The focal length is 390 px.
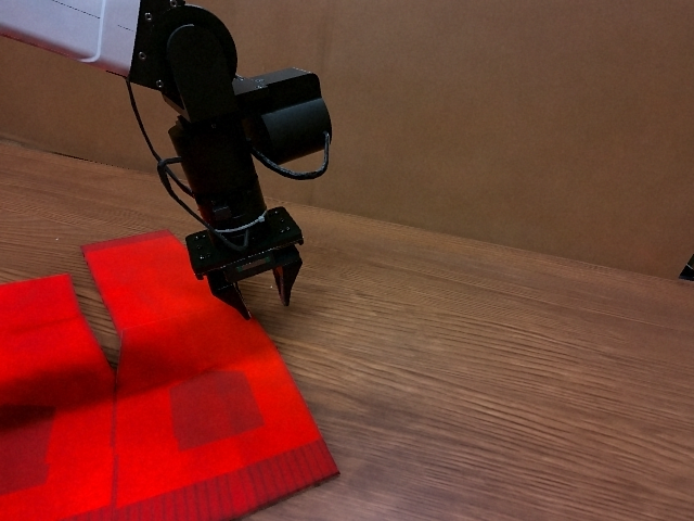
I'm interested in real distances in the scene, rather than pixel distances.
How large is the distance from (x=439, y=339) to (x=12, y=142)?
102.3cm

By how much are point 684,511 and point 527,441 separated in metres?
0.121

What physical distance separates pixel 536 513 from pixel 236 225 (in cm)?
32.8

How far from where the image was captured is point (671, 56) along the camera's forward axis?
0.538 meters

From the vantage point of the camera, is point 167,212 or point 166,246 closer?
point 166,246

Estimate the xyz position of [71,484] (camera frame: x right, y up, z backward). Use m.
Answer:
(-0.190, -0.154, -0.266)

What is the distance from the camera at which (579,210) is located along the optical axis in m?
0.657

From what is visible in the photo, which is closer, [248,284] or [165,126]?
[248,284]

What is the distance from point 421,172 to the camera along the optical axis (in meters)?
0.684

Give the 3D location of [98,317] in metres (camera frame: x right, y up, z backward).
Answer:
(-0.268, -0.061, -0.417)

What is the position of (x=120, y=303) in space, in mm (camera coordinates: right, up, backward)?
(-253, -48, -434)

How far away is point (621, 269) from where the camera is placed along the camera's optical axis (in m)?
0.689

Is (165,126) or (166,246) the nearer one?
(166,246)

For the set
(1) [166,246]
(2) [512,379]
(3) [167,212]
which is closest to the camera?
(2) [512,379]

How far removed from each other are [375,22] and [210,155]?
43.8cm

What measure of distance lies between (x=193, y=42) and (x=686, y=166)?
0.711 meters

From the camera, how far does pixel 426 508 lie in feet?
0.944

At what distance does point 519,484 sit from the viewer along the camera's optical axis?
1.028 ft

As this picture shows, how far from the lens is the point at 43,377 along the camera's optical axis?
338 millimetres

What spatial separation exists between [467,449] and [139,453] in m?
0.265

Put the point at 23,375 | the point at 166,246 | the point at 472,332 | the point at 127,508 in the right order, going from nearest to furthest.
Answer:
the point at 127,508 < the point at 23,375 < the point at 472,332 < the point at 166,246

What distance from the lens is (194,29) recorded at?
241mm

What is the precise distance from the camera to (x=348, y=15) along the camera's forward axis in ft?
1.960
